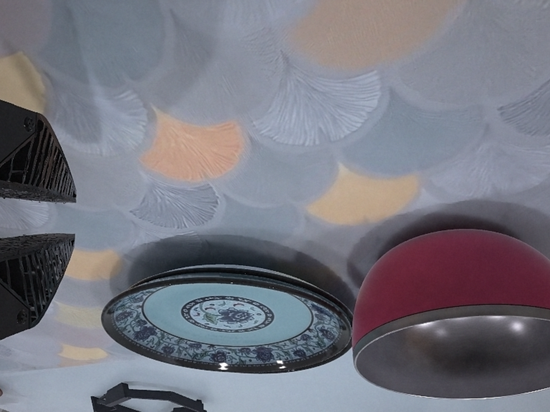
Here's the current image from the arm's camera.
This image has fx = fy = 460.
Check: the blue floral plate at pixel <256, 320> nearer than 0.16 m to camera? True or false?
false
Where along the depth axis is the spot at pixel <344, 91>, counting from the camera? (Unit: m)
Roughly 0.196 m.
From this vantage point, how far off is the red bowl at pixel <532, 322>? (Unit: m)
It's roughly 0.287 m from the lens.
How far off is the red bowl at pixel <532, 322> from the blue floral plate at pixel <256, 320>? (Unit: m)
About 0.181 m apart.
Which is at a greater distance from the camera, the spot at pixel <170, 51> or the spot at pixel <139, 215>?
The spot at pixel <139, 215> is the farther one.
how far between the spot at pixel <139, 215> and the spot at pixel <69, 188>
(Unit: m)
Approximately 0.094 m.
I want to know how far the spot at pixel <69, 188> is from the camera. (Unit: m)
The depth is 0.177 m.
